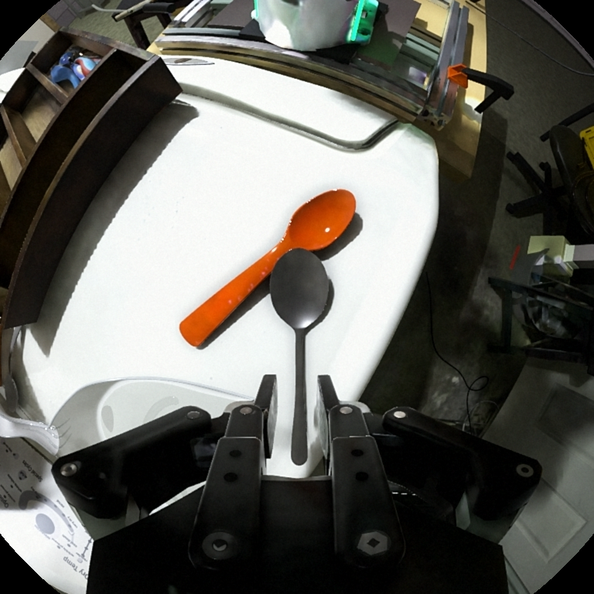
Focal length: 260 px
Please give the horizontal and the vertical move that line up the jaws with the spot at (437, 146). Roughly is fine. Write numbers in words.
Eight inches to the right, then ten inches up
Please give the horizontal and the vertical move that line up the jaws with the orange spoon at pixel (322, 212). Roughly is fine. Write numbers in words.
One inch to the right, then four inches up
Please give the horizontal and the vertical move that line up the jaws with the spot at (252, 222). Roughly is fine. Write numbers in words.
One inch to the left, then four inches up
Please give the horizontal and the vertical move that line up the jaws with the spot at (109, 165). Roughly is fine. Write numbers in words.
Six inches to the left, then six inches up
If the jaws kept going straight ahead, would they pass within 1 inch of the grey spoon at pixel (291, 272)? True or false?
False
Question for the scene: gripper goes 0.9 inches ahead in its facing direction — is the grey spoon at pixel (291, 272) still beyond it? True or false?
True
